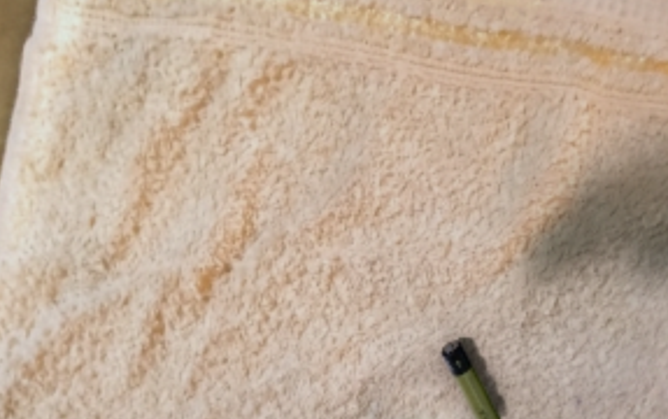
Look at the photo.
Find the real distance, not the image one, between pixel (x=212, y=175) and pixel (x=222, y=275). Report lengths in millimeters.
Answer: 44
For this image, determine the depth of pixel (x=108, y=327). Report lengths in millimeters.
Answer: 233
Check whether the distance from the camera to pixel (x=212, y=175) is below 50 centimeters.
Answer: yes
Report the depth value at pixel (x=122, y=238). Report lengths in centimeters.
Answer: 22.4
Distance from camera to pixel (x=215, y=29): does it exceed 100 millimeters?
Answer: yes
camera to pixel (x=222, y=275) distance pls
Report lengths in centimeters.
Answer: 22.1
